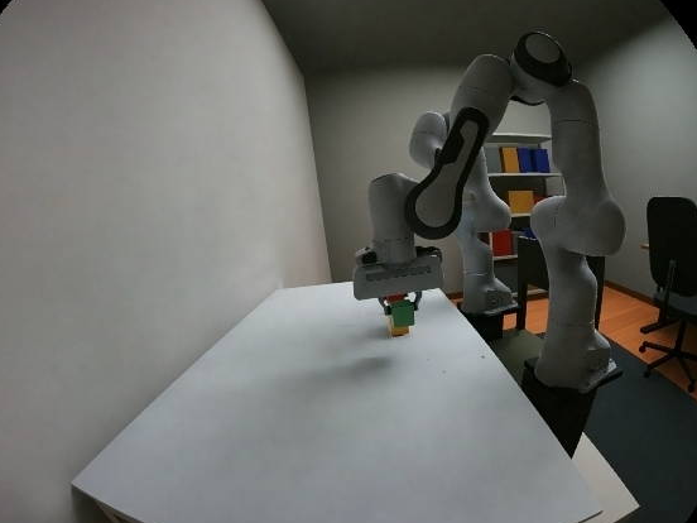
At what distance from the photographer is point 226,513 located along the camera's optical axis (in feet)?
0.80

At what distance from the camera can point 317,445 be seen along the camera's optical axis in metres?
0.38

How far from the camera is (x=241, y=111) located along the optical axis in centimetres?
118.6

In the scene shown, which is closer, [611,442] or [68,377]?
[68,377]

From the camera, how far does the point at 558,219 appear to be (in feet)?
1.49

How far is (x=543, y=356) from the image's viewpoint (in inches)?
20.51

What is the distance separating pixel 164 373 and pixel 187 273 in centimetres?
28.2

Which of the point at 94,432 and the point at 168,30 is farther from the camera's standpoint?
the point at 168,30

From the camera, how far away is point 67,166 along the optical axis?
33.5 centimetres

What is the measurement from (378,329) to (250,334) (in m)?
0.40

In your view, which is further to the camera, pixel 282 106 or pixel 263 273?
pixel 282 106

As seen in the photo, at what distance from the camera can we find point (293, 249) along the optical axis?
1.88m

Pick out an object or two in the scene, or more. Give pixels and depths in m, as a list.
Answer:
- green block (402, 316): 0.616 m

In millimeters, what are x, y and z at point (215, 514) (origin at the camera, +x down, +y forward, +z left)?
(309, 238, 161)

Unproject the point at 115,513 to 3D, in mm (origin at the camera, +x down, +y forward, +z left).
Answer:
(392, 230, 365)

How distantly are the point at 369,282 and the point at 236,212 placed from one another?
0.71 m

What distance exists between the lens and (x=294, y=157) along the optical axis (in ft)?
7.17

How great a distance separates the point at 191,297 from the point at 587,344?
967 mm
